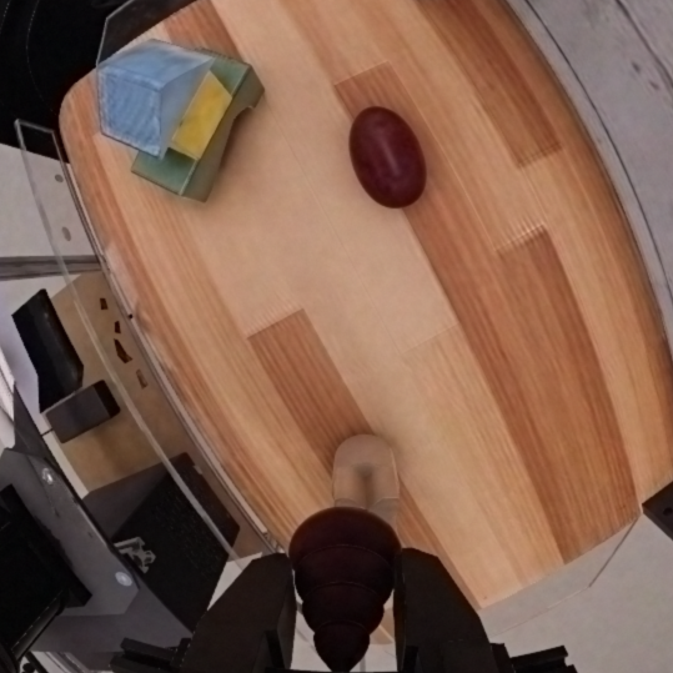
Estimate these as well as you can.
Tell me the distance from the viewpoint to the yellow block located at 195,135. Measure in metres.
0.137 metres.

What would you say the width of the dark red egg is in metres?
0.032 metres.

Between the brown toy tree and the dark red egg, which is nearer the lens?
The brown toy tree.

